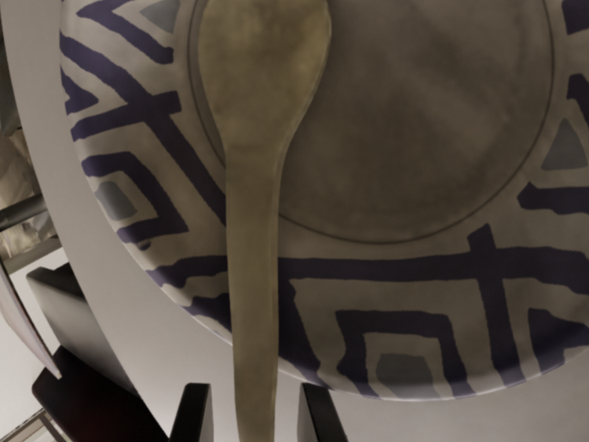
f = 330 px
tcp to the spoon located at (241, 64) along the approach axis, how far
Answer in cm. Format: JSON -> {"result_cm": 0.8}
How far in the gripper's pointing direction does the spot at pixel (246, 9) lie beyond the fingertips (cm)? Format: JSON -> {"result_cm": 0.6}
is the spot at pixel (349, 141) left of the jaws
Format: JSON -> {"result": false}
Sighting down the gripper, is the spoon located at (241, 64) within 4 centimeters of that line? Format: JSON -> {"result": false}
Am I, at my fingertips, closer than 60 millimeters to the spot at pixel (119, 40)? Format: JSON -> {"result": false}
